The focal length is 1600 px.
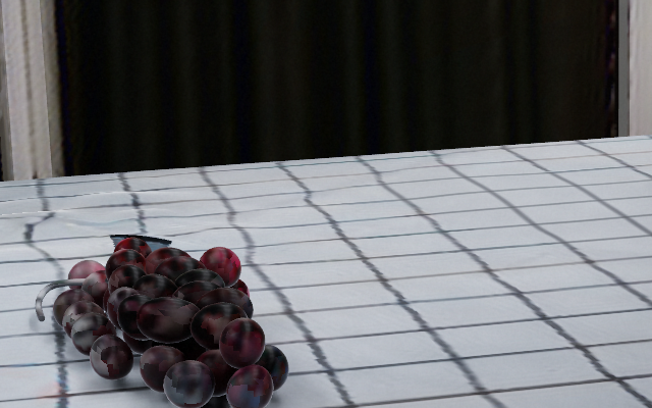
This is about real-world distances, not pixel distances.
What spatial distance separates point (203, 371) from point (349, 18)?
0.78m

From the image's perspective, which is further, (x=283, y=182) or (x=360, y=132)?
(x=360, y=132)

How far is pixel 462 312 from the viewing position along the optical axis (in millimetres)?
652

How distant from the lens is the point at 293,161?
976 millimetres

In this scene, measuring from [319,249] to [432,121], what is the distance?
1.822ft

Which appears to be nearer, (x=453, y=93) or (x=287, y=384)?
(x=287, y=384)

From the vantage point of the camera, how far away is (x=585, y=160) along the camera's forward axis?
950mm

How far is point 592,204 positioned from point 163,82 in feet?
1.85

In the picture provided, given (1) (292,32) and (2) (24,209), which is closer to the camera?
(2) (24,209)

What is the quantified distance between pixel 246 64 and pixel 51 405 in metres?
0.77

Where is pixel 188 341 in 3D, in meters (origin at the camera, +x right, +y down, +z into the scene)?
(-0.049, 0.049, 0.572)

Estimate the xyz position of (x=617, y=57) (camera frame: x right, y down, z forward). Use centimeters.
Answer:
(23.2, -11.6, 127.4)

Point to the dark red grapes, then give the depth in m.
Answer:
(198, 325), 0.553 m

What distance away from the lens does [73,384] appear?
58.0cm

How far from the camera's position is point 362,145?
1.31 m

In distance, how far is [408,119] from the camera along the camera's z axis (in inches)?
51.34

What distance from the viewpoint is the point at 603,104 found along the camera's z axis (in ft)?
4.21

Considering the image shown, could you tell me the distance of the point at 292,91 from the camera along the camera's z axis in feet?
4.29
